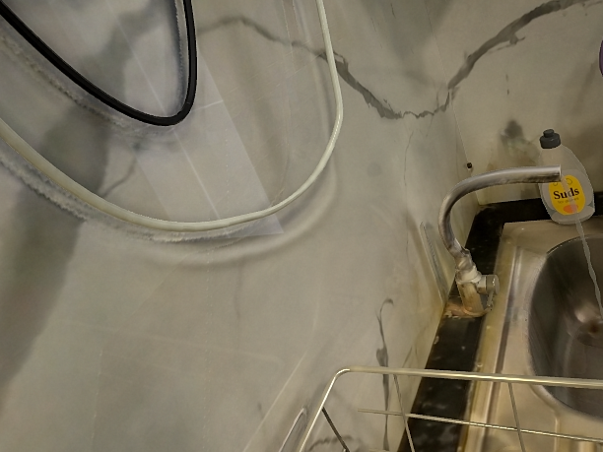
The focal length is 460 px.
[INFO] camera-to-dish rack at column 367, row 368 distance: 43.6 centimetres.
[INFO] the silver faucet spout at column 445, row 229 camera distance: 72.0 centimetres.
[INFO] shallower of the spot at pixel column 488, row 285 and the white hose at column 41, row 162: The white hose at column 41, row 162.
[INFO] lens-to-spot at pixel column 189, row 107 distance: 34.2 centimetres.
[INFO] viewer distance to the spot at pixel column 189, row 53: 35.1 centimetres.
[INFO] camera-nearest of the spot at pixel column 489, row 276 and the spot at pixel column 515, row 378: The spot at pixel column 515, row 378.
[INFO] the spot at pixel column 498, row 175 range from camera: 63.3 centimetres.
